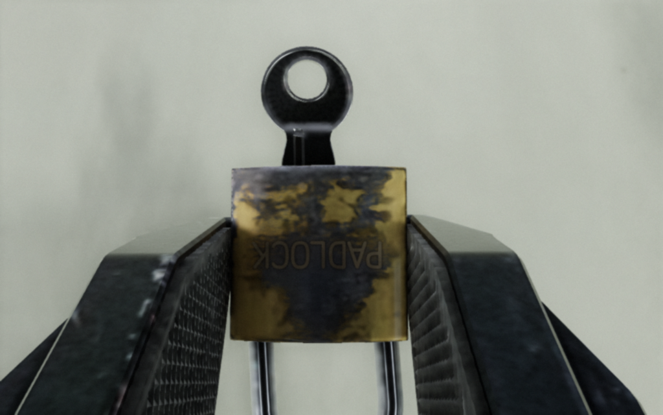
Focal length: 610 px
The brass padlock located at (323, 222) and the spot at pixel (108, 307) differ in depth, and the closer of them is the spot at pixel (108, 307).
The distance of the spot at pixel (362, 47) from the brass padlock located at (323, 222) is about 0.080 meters.
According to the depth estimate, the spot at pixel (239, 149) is 0.138 meters from the camera.
